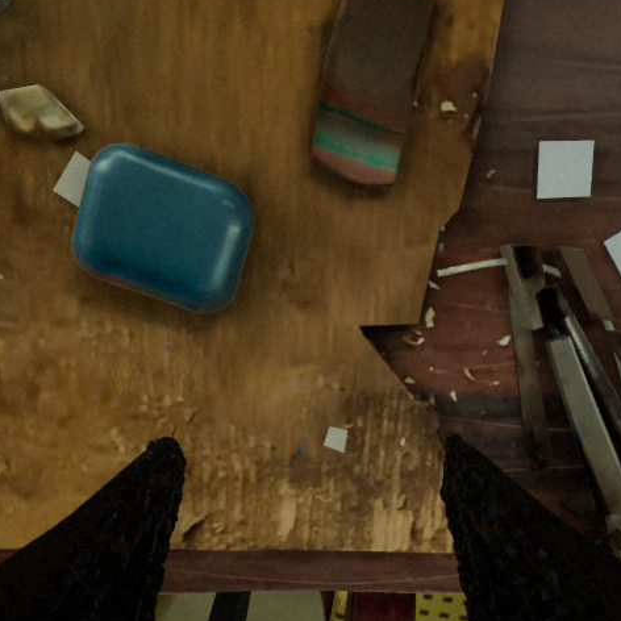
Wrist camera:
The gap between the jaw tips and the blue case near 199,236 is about 74 mm.
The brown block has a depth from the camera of 127 mm.
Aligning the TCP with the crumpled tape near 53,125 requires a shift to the left.
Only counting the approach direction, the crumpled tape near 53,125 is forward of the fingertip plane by 76 mm.
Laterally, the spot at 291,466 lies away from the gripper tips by 8 mm left.
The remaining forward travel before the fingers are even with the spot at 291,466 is 28 mm.
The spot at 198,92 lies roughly 126 mm from the fingertips.
